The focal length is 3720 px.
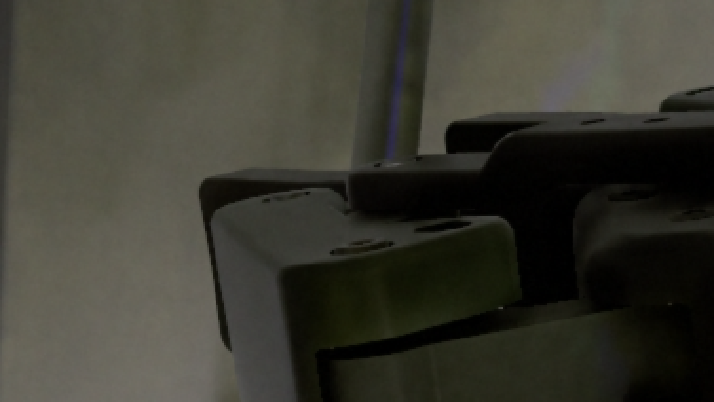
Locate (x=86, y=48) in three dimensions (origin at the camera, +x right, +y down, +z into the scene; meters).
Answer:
(-0.033, -0.019, 0.455)

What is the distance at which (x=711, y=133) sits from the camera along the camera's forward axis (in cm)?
36.5

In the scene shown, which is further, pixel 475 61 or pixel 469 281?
pixel 475 61

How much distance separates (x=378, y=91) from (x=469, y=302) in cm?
10.5

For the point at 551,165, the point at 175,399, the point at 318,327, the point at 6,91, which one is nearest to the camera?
the point at 318,327

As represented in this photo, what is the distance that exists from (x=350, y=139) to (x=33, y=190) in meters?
0.05

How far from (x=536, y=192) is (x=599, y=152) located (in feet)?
0.04

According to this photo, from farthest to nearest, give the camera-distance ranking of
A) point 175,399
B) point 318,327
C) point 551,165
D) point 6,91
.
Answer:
point 175,399 → point 6,91 → point 551,165 → point 318,327

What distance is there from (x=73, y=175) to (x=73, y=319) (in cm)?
2.1

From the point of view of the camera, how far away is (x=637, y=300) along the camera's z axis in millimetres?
343

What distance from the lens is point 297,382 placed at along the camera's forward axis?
0.34m

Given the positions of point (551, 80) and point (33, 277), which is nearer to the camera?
point (33, 277)

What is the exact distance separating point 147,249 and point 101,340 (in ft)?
0.04

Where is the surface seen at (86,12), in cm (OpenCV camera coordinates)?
(-3.3, -2.3, 45.2)

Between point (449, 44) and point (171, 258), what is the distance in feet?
0.16

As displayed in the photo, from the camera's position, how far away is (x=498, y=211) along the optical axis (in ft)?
1.28

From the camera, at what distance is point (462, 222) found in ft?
1.16

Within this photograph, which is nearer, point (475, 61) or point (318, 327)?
point (318, 327)

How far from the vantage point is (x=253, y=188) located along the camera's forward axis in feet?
1.43

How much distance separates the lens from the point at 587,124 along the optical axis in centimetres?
38.6

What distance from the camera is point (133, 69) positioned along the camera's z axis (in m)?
0.46

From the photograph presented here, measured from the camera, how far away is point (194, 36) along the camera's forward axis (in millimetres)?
465

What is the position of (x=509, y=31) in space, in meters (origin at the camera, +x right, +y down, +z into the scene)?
(0.020, -0.023, 0.499)
